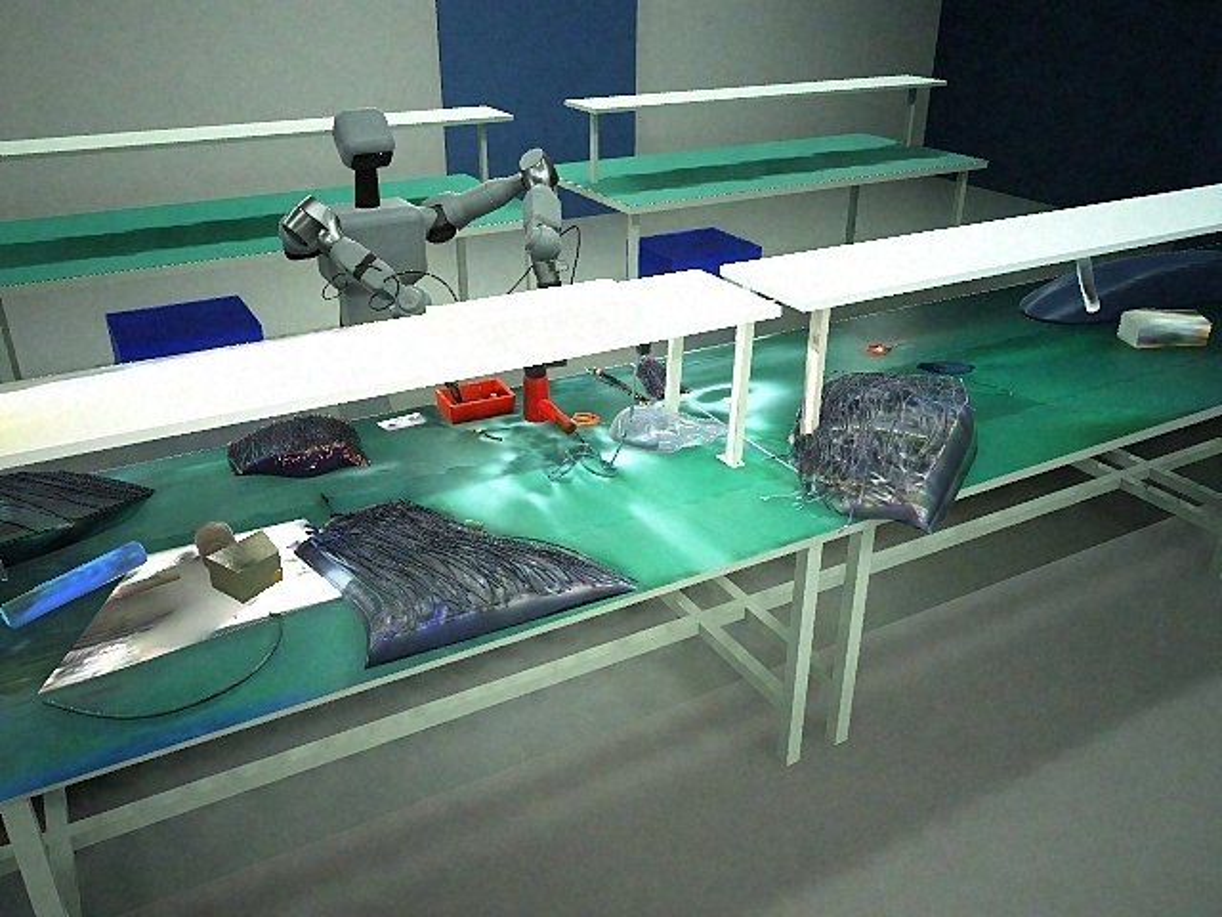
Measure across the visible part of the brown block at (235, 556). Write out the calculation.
True size ≈ 13.0 cm
Endpoints: (210, 572), (269, 537)
Size in the image = √((269 - 210)² + (572 - 537)²) = 69 px
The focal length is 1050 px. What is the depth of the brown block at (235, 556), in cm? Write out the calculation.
Depth = focal length × true size / size in the image = 1050 × 13.0 / 69 = 197.8 cm
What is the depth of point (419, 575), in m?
2.019
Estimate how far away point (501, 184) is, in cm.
313.2
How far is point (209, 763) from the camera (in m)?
2.689
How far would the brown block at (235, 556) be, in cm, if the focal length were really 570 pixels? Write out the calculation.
Depth = focal length × true size / size in the image = 570 × 13.0 / 69 = 107.4 cm
